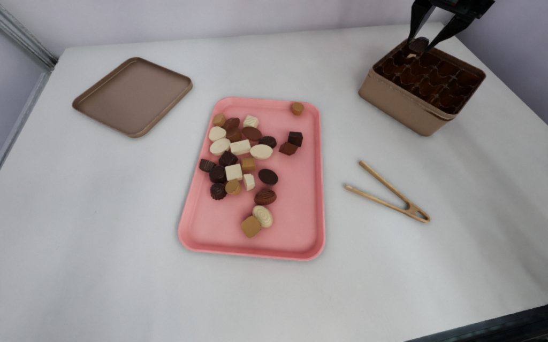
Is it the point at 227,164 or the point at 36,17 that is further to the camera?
the point at 36,17

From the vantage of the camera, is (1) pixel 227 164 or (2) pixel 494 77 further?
(2) pixel 494 77

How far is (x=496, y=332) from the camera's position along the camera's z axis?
10.19 inches

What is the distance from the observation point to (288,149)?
0.323 meters

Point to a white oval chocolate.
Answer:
(265,149)

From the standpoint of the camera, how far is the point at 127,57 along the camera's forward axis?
0.457 meters

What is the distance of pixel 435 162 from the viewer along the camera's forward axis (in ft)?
1.142

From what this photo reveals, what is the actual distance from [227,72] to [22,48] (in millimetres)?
518

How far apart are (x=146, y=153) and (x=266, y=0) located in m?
0.473

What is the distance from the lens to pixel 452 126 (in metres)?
0.388

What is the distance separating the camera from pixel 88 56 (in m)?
0.453

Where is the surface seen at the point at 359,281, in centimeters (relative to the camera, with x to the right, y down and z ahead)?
(12.4, 16.1, 25.8)

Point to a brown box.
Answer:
(400,111)

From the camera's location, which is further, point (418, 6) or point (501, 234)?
point (501, 234)

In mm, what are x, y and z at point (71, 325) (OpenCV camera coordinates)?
(-259, 198, 228)

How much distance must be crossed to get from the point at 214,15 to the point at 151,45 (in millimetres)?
190

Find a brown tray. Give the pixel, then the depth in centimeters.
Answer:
[130,92], 40.3 centimeters

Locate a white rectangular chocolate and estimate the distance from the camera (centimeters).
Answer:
[240,150], 32.5 centimeters

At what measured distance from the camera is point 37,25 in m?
0.419

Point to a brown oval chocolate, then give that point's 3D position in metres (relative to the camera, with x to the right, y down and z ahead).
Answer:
(259, 199), at (-0.023, 0.046, 0.285)

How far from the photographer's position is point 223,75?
438 millimetres

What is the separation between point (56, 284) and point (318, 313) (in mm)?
363
